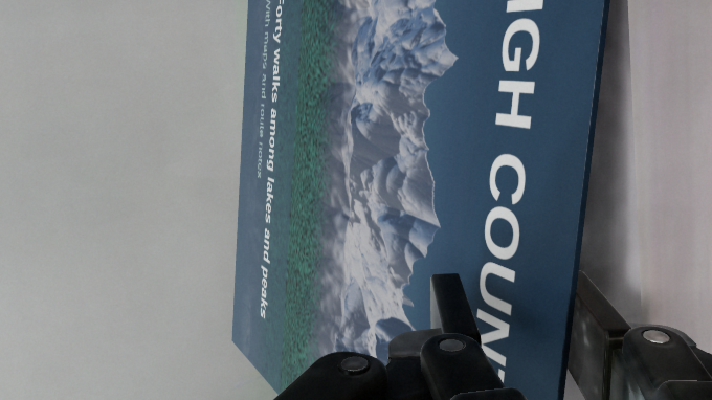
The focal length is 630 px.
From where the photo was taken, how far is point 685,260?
17.1 centimetres

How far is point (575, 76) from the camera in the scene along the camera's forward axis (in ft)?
0.464

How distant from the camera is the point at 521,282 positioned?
159mm

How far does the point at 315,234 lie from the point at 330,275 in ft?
0.068

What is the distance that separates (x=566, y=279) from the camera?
14.6cm

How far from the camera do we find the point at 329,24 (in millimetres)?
251

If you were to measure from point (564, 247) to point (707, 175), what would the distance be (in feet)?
0.188

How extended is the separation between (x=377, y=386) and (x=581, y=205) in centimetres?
6.5

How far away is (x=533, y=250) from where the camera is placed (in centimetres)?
15.5

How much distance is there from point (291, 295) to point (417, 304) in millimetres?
101

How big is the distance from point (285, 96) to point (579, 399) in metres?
0.178

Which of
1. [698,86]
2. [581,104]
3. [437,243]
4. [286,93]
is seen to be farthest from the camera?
[286,93]

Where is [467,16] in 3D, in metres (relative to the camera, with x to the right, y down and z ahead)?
(0.032, -0.052, 0.175)

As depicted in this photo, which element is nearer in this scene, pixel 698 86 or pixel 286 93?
pixel 698 86

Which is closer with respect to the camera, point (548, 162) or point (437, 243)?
point (548, 162)

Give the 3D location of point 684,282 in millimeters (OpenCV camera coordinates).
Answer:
(93, 23, 173)

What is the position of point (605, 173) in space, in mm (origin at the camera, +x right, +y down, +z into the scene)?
(66, -7, 163)

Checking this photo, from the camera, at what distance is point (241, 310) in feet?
1.150

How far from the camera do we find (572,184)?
5.64 inches

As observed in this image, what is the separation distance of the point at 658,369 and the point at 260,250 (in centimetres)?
23.8

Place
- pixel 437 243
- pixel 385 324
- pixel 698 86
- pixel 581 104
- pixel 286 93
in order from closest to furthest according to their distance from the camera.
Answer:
1. pixel 581 104
2. pixel 698 86
3. pixel 437 243
4. pixel 385 324
5. pixel 286 93

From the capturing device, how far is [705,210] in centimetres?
17.2

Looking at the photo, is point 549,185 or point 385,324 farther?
point 385,324
